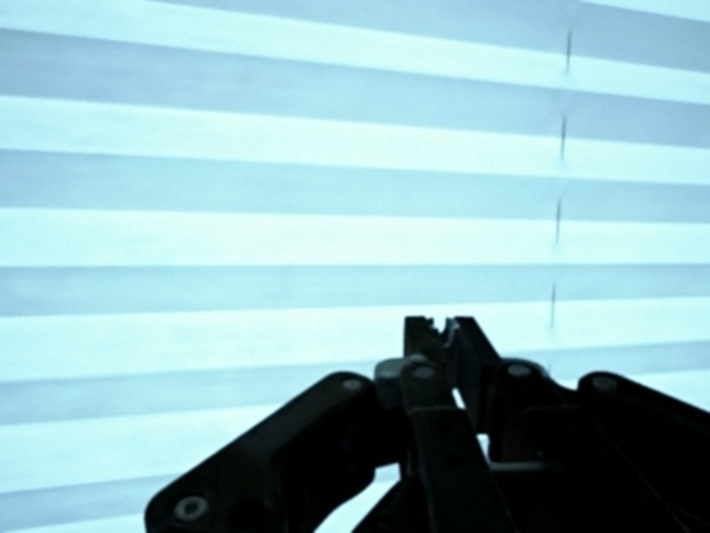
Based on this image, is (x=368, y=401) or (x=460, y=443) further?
(x=368, y=401)

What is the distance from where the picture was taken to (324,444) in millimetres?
123

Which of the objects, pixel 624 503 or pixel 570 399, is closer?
pixel 624 503

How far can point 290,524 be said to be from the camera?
0.10m

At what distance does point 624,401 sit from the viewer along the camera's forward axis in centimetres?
11.2

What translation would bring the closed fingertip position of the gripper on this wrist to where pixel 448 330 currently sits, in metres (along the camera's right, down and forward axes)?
(0.003, -0.005, -0.005)

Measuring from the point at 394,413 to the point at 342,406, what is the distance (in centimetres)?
1.5

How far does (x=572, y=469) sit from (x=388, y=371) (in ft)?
0.19

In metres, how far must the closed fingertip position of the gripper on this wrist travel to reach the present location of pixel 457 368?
0.01

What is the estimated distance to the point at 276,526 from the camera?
0.08 m

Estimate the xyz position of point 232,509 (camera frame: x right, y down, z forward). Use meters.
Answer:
(-0.020, 0.039, 0.080)

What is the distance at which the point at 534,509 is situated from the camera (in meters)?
0.08

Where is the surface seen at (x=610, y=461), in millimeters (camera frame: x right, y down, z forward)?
(44, 34, 86)

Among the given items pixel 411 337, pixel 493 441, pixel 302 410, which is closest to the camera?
pixel 302 410

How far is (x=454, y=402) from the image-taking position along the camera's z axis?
11.0 cm

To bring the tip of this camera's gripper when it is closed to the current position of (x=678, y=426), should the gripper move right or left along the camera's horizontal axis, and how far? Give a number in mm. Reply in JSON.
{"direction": "right", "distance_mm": 39}

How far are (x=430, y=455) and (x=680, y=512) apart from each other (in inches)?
1.66

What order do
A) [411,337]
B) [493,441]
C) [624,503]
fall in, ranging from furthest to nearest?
1. [411,337]
2. [493,441]
3. [624,503]

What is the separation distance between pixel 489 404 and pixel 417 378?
0.02 metres

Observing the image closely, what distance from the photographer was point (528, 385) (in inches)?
4.60

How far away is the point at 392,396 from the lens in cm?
12.2

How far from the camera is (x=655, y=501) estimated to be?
0.08 m

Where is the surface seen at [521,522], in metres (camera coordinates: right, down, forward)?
(0.027, 0.042, 0.081)

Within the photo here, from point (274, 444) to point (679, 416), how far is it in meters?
0.09

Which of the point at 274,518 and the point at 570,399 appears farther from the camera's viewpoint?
the point at 570,399

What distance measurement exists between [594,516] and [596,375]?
0.05 metres
